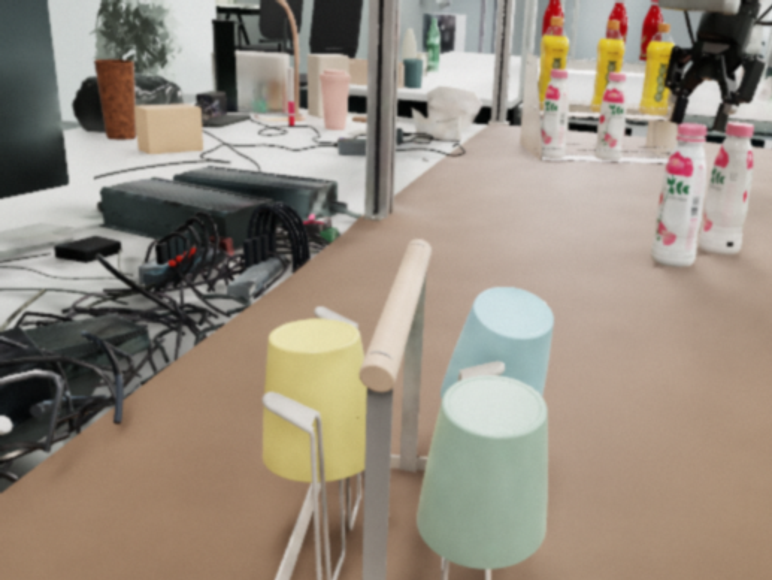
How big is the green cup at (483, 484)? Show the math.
Real size ≈ 10.4 cm
Endpoints: (479, 569), (489, 375)
Apparent size = √((489 - 479)² + (569 - 375)²) = 194 px
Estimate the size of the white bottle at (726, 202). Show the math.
Real size ≈ 18.3 cm
Endpoints: (717, 253), (739, 133)
Apparent size = √((739 - 717)² + (253 - 133)²) = 122 px
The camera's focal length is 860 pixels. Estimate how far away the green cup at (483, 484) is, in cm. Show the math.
Distance = focal length × real size / apparent size = 860 × 10.4 / 194 = 46.1 cm
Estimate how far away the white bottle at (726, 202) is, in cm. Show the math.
Distance = focal length × real size / apparent size = 860 × 18.3 / 122 = 129.0 cm
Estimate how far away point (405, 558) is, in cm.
59.2
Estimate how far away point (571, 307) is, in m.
1.09
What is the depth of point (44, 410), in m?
0.70
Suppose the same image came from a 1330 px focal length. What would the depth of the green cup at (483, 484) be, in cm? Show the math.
Distance = focal length × real size / apparent size = 1330 × 10.4 / 194 = 71.3 cm
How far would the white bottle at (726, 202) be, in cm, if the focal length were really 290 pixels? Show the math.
Distance = focal length × real size / apparent size = 290 × 18.3 / 122 = 43.5 cm
